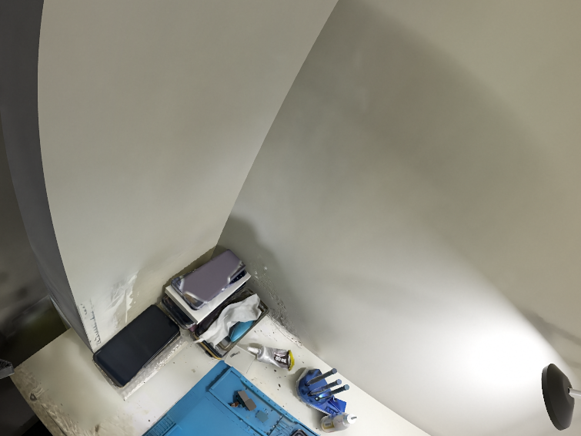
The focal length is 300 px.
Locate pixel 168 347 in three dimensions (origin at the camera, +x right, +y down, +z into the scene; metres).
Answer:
(-0.225, 0.237, 0.484)

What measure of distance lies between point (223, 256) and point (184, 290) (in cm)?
11.5

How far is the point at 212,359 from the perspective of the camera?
516mm

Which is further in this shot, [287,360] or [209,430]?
[287,360]

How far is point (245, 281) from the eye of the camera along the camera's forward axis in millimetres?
594

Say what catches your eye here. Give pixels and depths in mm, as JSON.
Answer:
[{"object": "black phone", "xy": [115, 355], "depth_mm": 412}, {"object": "white bottle", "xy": [338, 423], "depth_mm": 463}, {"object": "white box", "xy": [196, 315], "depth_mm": 482}]

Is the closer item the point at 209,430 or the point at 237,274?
the point at 209,430

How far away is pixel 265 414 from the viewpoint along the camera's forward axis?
0.478 meters

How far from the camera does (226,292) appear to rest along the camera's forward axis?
0.544m

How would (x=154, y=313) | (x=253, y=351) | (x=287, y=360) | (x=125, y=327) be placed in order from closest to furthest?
(x=125, y=327) → (x=154, y=313) → (x=253, y=351) → (x=287, y=360)

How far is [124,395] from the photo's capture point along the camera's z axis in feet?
1.285

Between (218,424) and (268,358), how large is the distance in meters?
0.165

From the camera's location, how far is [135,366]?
0.415 meters

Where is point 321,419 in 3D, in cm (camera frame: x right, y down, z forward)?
(6.2, 41.0, 51.2)

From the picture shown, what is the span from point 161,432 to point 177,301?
0.783 ft

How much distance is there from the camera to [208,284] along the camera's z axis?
0.522 metres

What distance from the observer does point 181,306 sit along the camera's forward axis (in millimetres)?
484

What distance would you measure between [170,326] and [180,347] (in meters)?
0.048
